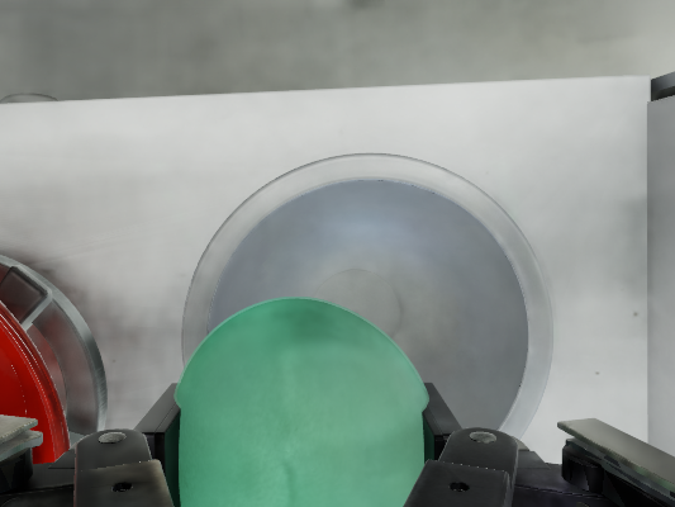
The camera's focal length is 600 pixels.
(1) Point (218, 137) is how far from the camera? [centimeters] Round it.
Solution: Its depth is about 25 centimeters.
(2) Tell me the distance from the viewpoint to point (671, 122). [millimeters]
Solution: It's 250 millimeters away.
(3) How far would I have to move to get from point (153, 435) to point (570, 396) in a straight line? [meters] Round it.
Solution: ~0.21 meters
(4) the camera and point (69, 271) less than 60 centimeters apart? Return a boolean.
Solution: True
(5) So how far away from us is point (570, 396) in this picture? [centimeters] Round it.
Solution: Roughly 28 centimeters.
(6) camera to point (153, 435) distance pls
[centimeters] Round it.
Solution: Maybe 12 centimeters.
